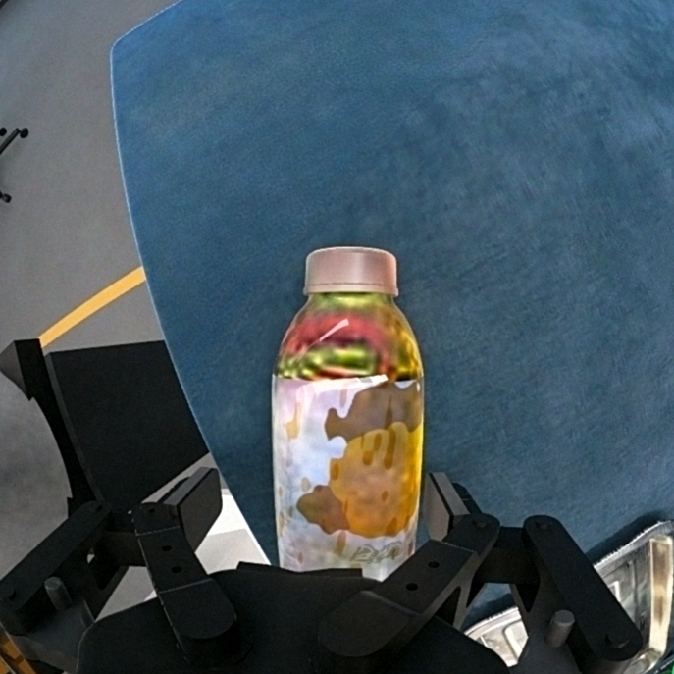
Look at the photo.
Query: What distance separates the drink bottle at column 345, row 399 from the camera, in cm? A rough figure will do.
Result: It's about 12 centimetres away.
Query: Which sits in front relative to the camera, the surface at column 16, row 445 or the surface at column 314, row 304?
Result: That would be the surface at column 314, row 304.
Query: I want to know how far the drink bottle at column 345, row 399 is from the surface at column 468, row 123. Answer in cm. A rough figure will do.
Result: Looks like 16 centimetres.
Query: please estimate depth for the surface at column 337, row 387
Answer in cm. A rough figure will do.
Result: 12 centimetres.
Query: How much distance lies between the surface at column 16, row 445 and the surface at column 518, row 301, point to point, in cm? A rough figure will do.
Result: Somewhere around 32 centimetres.
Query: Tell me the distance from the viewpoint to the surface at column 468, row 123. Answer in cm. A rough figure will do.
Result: The surface at column 468, row 123 sits about 16 centimetres away.
